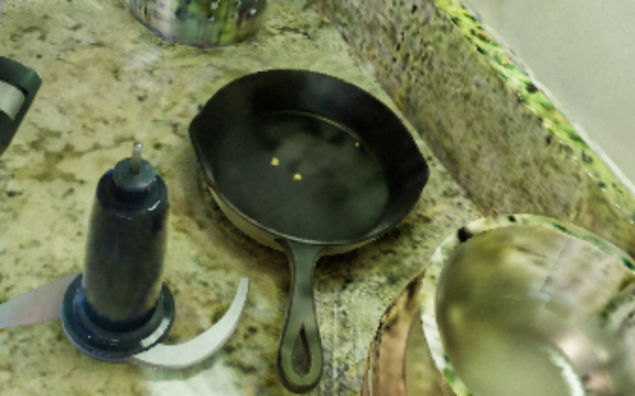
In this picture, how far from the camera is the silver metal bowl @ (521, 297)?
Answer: 47.0 cm
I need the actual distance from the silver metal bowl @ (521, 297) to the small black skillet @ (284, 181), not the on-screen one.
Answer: 19.6 cm
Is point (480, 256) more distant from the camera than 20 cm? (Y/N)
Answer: Y
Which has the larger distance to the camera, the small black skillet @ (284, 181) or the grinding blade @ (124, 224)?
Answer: the small black skillet
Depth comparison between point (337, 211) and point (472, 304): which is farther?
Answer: point (337, 211)
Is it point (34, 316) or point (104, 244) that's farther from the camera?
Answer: point (34, 316)
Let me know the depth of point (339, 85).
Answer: 63.8 cm
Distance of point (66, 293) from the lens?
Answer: 49.6 cm
